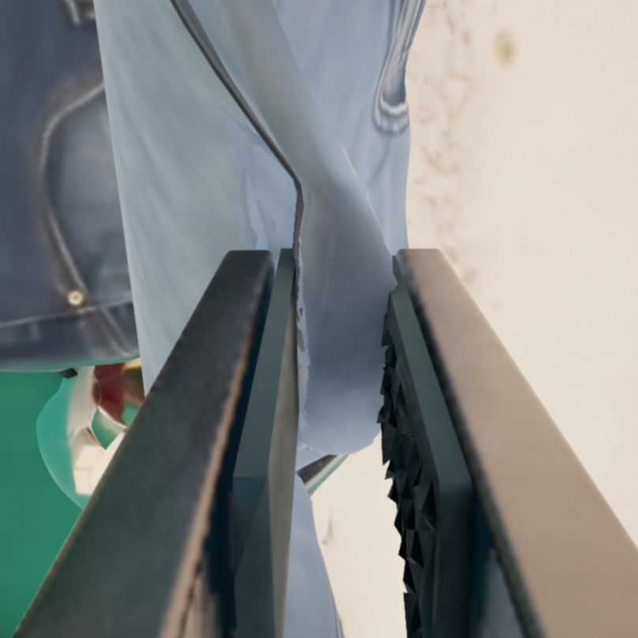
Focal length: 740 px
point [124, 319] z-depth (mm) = 385
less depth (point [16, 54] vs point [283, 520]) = point [283, 520]
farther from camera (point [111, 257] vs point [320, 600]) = point [111, 257]
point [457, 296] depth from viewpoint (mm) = 75
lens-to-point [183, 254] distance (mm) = 124
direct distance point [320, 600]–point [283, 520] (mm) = 133
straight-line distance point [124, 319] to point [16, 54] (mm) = 135
